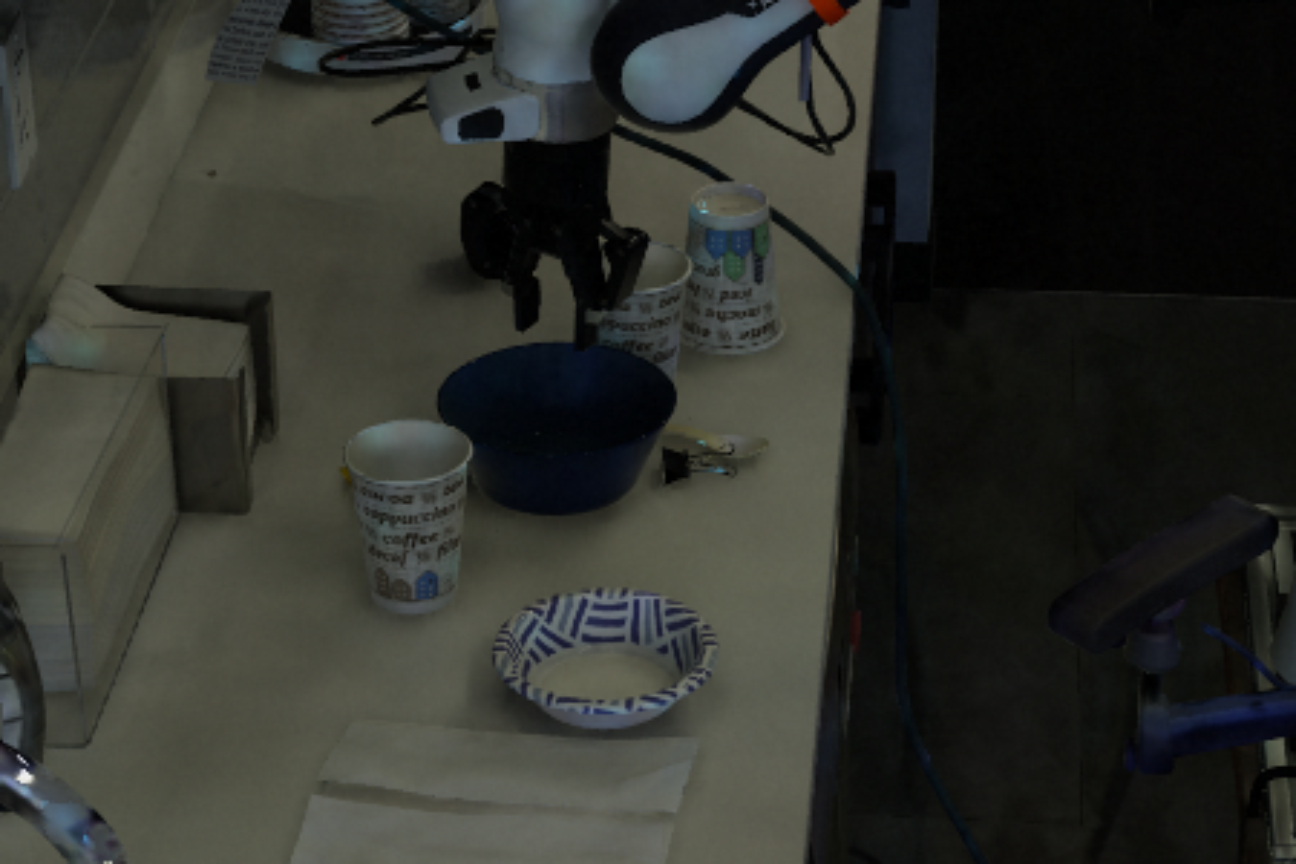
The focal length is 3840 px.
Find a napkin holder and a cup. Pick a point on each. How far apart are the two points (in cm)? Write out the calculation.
Napkin holder: pixel (197, 407), depth ~ 273.6 cm
Cup: pixel (424, 493), depth ~ 260.1 cm
Gap across the image ~ 18.3 cm
Depth gap = 273.6 - 260.1 = 13.5 cm
Distance = sqrt(gap across the image**2 + depth gap**2) = sqrt(18.3**2 + 13.5**2) = 22.7 cm
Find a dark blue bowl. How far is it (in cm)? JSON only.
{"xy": [563, 398], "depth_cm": 287.2}
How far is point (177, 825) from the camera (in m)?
2.436
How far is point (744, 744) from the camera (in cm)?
252.1
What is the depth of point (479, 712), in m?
2.552
